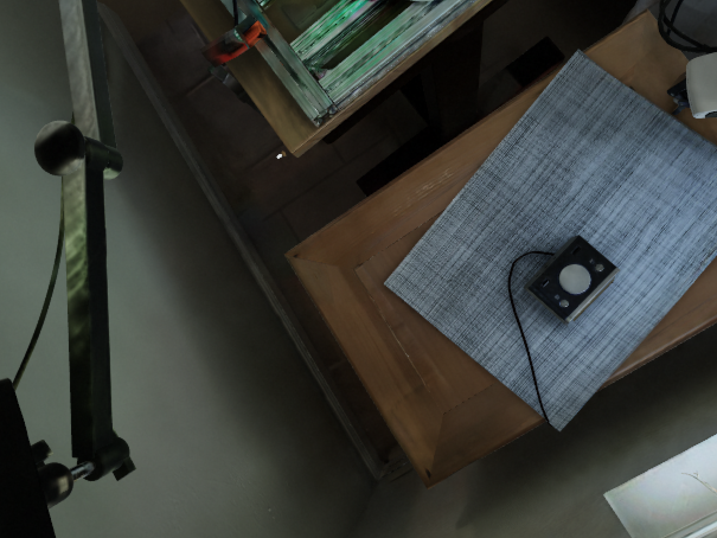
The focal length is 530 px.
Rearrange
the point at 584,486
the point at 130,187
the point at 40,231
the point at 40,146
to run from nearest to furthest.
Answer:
the point at 40,146
the point at 584,486
the point at 40,231
the point at 130,187

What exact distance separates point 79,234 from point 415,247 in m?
0.508

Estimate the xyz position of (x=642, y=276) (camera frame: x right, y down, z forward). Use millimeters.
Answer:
(400, 11, 750)

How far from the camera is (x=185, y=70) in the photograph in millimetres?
1615

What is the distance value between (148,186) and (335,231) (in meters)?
0.561

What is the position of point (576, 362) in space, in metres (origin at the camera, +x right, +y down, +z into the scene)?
(0.311, 0.133, 0.762)

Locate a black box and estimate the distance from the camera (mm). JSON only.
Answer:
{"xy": [593, 273], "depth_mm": 702}

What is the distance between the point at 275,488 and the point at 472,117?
0.909 metres

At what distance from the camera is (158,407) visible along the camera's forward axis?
77.5 centimetres

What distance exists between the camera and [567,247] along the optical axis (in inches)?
28.18

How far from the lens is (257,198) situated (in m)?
1.552

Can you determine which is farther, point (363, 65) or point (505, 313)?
point (505, 313)

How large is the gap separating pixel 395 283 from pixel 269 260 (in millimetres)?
787

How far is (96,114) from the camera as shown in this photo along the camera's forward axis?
0.423 m

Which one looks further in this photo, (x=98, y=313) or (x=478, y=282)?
(x=478, y=282)

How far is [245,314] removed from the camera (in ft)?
4.125

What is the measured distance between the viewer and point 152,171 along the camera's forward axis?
1.249 metres

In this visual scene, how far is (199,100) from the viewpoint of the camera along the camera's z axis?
1601 mm
